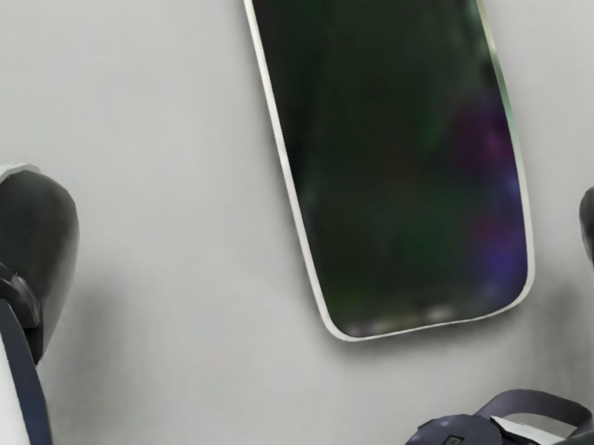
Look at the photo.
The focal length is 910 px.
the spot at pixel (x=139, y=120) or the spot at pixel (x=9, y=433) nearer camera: the spot at pixel (x=9, y=433)
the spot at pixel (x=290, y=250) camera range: 23 cm
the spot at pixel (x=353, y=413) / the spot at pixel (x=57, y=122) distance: 11 cm
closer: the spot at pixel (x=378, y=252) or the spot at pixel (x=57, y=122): the spot at pixel (x=378, y=252)
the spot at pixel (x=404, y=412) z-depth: 23 cm
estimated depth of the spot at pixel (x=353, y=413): 23 cm
